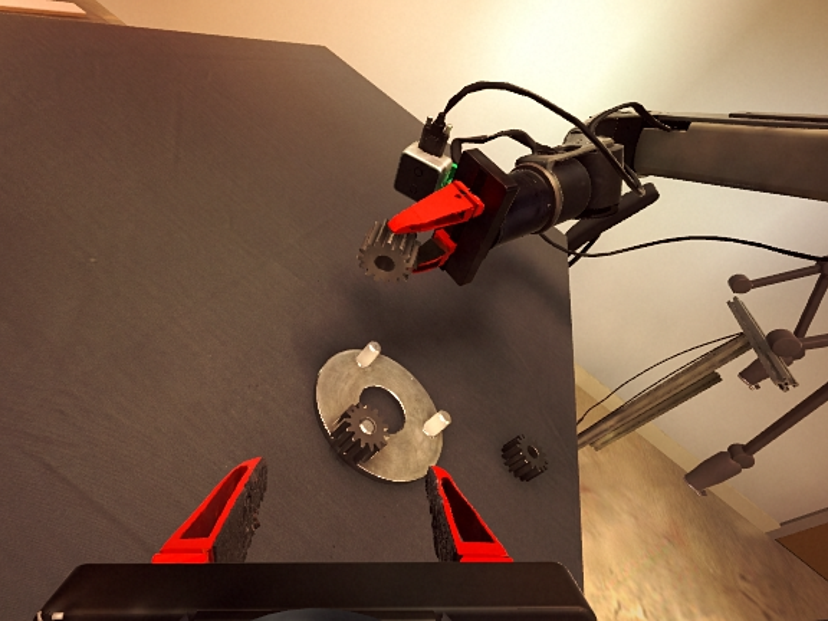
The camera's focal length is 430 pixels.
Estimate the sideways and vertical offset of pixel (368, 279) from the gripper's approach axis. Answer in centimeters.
Right 1.2cm / up 3.6cm.

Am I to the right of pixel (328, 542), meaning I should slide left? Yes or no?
Yes.

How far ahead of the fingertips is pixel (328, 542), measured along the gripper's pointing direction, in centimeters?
Approximately 10.8cm.

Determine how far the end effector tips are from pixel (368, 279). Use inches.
Approximately 15.4in.

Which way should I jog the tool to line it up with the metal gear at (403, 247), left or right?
Right.

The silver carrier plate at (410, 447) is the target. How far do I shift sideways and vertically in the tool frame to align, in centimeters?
Right 4.9cm / down 9.7cm.

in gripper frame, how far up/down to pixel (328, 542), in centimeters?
Down 12.1cm.

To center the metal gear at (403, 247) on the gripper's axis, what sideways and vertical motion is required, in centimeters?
Right 3.5cm / up 8.3cm.

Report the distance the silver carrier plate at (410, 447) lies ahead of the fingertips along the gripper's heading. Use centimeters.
Approximately 20.1cm.

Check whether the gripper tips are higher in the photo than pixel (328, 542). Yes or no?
Yes.

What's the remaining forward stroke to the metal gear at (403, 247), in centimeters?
Approximately 14.8cm.

